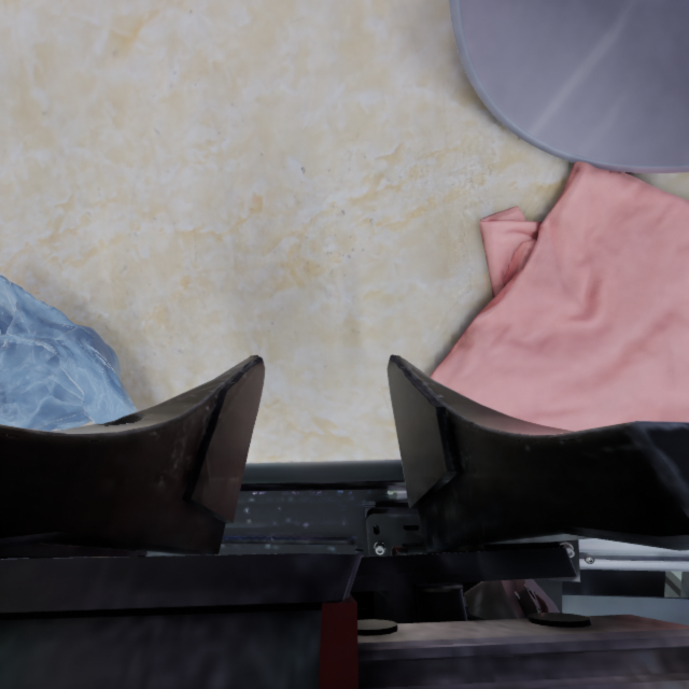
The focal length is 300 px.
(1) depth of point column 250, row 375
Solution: 4.8 inches
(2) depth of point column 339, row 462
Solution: 12.9 inches
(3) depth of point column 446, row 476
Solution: 3.2 inches
